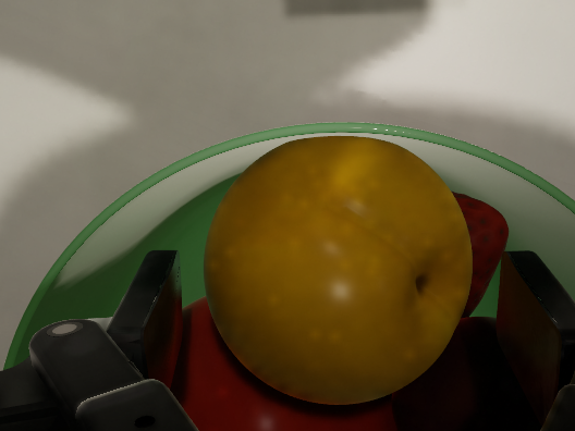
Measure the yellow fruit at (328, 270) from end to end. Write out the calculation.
Actual span ≈ 5.7 cm
Opposite edges: (203, 270), (472, 270)
Span in the image = 472 - 203 = 269 px
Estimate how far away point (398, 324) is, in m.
0.137
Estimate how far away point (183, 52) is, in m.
0.220
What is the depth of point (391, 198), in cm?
14.0
